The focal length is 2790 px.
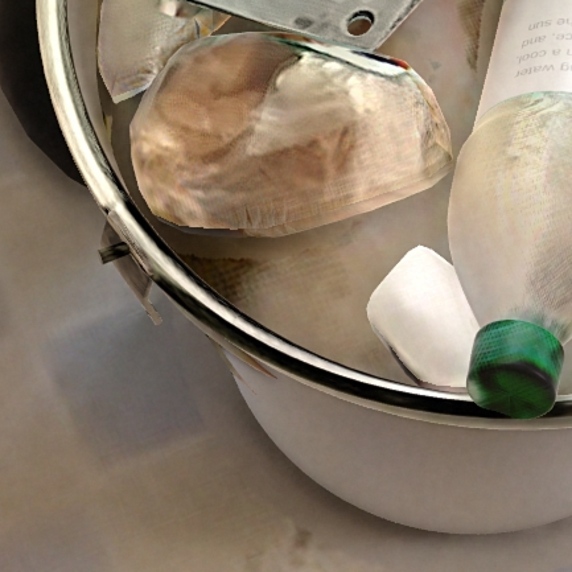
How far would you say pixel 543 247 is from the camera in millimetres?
909

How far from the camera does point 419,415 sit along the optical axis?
0.927 m

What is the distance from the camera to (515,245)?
0.911 m

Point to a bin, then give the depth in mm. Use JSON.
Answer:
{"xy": [463, 469], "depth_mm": 1048}

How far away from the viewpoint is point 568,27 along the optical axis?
3.135 ft

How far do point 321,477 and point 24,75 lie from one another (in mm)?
227

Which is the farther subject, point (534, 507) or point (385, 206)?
point (534, 507)

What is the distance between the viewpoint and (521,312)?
0.907 metres

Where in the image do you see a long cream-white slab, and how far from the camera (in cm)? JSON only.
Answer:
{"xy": [149, 25], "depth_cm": 99.7}

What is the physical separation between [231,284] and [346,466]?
14.0 cm

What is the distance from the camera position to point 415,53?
1.006 metres

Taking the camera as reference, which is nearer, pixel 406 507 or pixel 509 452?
pixel 509 452

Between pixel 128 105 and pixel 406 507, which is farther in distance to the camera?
pixel 406 507

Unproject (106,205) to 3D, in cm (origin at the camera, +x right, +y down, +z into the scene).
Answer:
(-6.2, -2.8, 95.6)

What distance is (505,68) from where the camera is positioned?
0.959 meters

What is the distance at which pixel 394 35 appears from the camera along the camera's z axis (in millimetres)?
1007

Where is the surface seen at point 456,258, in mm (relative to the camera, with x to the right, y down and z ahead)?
(57, -9, 934)

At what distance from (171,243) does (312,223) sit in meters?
0.057

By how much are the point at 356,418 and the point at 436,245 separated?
0.069m
